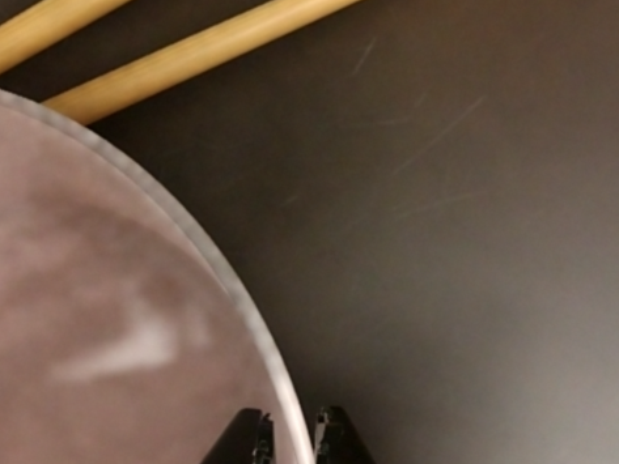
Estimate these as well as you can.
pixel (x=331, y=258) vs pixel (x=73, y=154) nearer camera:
pixel (x=73, y=154)
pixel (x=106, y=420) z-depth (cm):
12.9
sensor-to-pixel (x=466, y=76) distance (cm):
12.6
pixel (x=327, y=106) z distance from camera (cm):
13.1
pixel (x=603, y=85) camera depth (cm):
12.1
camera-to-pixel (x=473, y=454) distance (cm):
12.0
